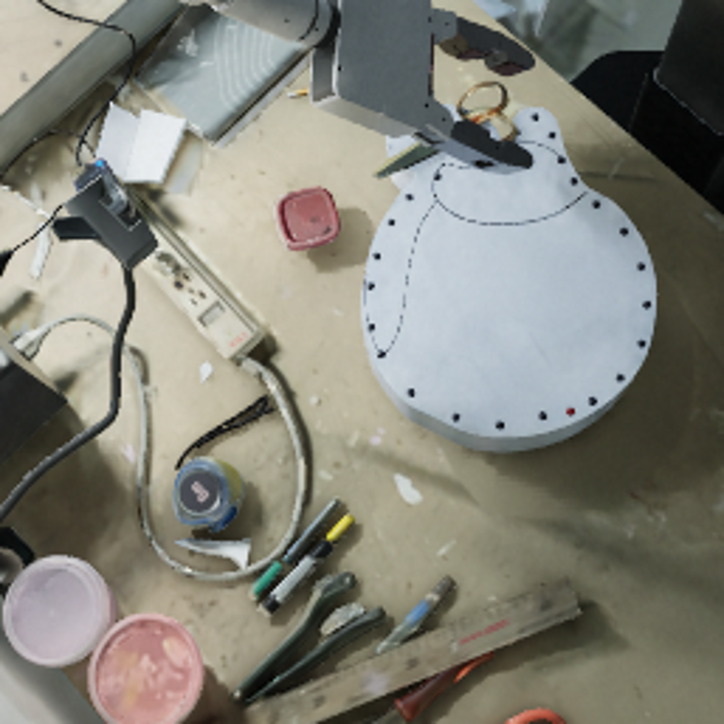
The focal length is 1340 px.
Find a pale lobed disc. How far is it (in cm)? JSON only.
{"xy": [477, 294], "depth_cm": 147.4}
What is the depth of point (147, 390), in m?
1.574
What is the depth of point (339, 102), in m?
1.286
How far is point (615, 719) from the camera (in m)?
1.407
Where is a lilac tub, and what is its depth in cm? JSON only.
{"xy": [60, 615], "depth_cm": 140.0}
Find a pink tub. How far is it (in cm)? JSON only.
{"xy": [133, 660], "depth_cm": 138.0}
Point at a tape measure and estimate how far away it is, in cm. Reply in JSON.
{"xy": [207, 477], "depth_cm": 149.4}
